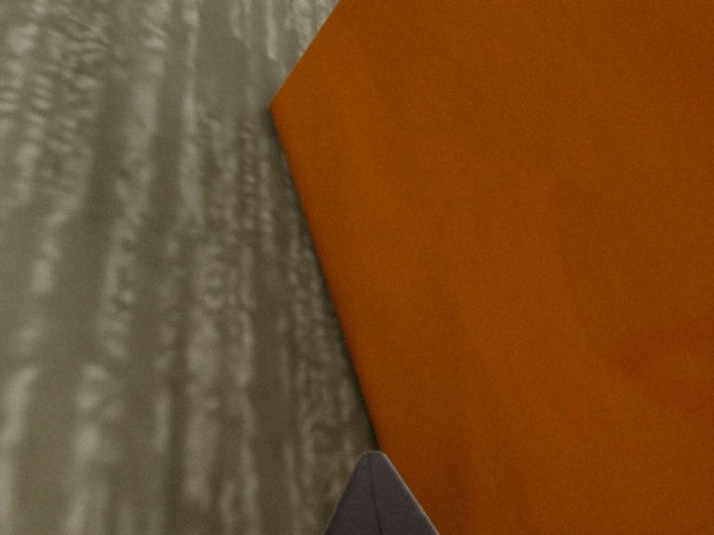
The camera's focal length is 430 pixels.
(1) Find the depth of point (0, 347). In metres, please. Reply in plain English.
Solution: From where the picture was taken, point (0, 347) is about 0.117 metres away.
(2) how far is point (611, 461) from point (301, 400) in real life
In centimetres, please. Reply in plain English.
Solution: In the real scene, point (301, 400) and point (611, 461) are separated by 10.1 centimetres, point to point.
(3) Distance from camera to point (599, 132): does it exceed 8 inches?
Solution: No.
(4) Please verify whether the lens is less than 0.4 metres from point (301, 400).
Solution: Yes.
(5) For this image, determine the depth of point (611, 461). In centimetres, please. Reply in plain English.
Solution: The camera is separated from point (611, 461) by 11.1 centimetres.
